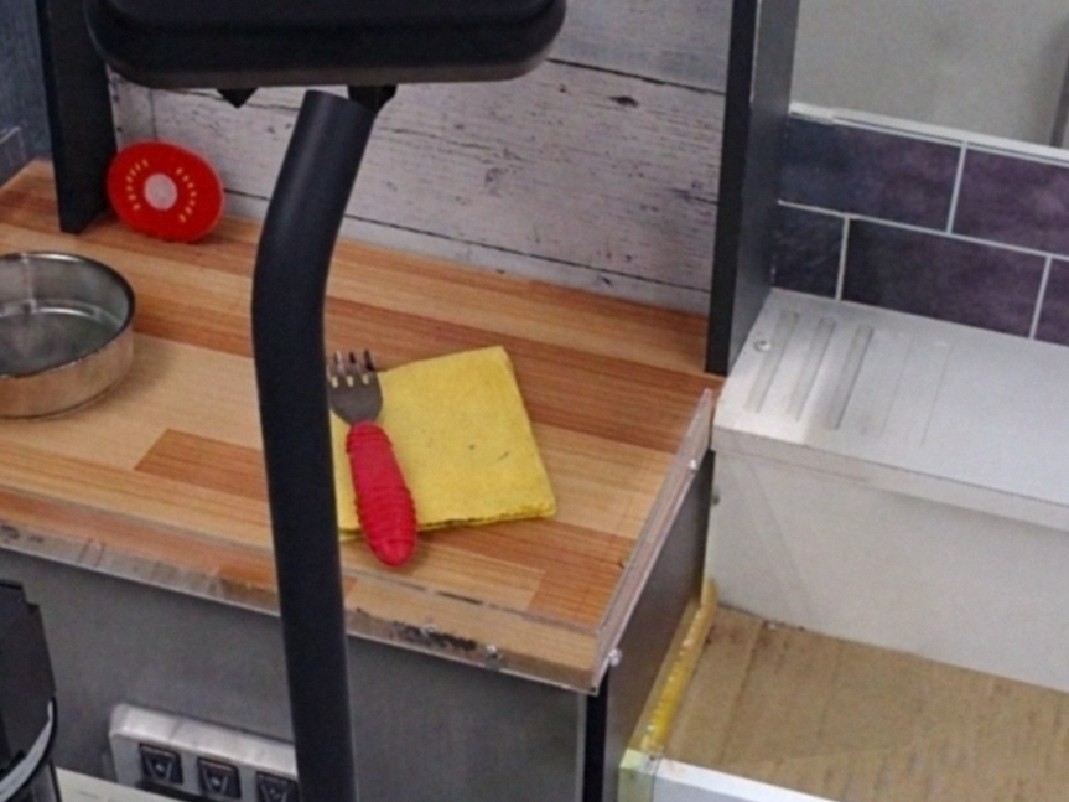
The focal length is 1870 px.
I'd like to know the width of the red toy food at pixel column 144, row 175. (in cm) Round it. Answer in JSON. Answer: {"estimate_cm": 6}
Which is at a greater distance from the camera, the fork at pixel column 388, row 543 or the red toy food at pixel column 144, row 175? Answer in JSON. Answer: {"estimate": "red toy food"}
Distance of the fork at pixel column 388, row 543 relative to the red toy food at pixel column 144, row 175 in cm? Round it. Answer in JSON. Answer: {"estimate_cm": 29}
